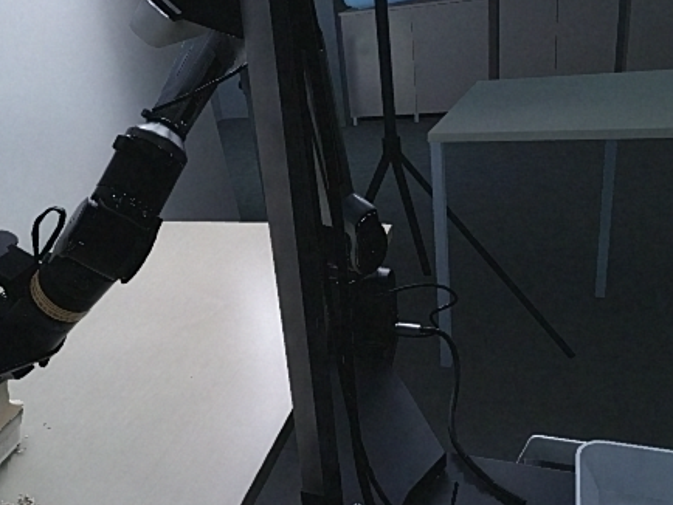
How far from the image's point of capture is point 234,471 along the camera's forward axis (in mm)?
686

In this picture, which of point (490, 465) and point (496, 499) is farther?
point (490, 465)

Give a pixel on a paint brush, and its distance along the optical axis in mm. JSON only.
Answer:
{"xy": [6, 415], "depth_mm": 696}

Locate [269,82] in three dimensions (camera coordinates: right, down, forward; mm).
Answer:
(-40, -99, 392)

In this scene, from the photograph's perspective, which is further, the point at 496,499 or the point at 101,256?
the point at 496,499

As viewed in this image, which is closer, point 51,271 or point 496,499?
point 51,271

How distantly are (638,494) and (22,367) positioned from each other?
57.0cm

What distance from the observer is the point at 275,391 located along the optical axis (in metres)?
0.811

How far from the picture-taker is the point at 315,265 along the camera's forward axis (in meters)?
0.472

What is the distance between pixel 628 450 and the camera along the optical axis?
2.035ft

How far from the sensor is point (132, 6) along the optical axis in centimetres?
161.3

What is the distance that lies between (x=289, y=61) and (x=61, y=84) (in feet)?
3.743

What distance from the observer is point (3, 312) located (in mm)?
584

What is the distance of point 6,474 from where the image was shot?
2.339 ft

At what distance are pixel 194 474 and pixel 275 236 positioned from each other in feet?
1.214

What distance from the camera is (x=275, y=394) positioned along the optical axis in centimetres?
80.5

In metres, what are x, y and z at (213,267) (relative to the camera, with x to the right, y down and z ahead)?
(-0.222, 0.027, 1.171)

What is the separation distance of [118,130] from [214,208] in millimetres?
513
